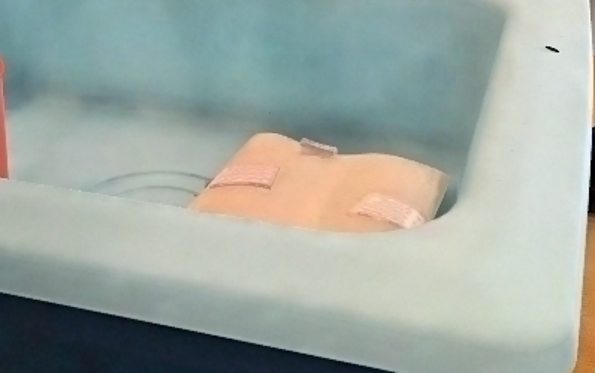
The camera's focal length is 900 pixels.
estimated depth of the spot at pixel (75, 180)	311 mm
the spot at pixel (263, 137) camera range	305 mm
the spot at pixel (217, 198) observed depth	266 mm
